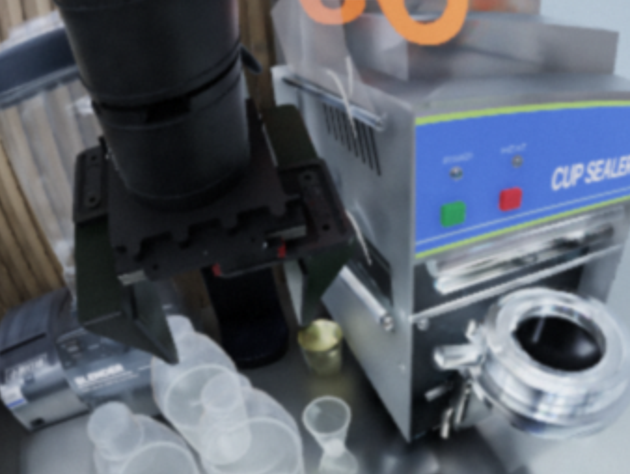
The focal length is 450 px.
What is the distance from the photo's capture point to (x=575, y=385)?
1.078ft

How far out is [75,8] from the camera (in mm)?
103

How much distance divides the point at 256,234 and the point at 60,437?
1.880 ft

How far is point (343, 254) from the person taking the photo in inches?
8.05

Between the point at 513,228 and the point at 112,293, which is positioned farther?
the point at 513,228

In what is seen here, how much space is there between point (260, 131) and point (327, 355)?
15.59 inches

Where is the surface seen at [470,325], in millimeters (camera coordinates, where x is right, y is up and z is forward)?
(150, -84, 411)

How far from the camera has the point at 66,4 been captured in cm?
10.5

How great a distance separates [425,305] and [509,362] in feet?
0.310

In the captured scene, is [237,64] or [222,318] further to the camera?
[222,318]

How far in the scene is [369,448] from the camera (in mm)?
476

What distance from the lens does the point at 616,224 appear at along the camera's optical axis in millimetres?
406

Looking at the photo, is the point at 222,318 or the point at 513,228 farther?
the point at 222,318

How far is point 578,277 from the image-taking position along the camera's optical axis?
47.2 cm

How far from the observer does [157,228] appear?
0.576 feet

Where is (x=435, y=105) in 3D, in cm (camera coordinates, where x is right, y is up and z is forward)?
(7.0, 8.1, 26.1)

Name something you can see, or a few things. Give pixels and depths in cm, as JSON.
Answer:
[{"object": "small clear measuring cup", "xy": [330, 430], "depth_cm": 44.1}, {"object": "small metal cup", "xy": [325, 361], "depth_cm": 55.4}, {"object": "clear container", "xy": [241, 433], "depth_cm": 33.1}]

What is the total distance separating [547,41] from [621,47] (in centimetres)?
73.6
